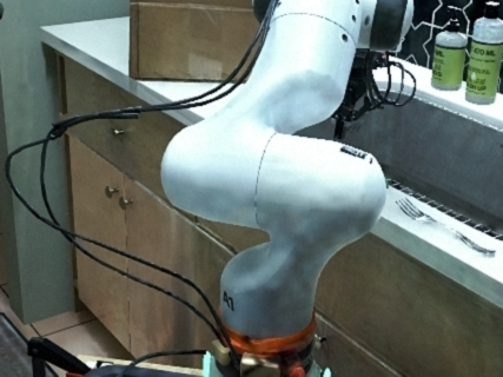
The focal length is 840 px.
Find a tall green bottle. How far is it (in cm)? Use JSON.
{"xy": [494, 43], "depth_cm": 171.3}
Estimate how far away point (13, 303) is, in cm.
259.9
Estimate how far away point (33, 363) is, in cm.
115.4
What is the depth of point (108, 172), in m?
2.128
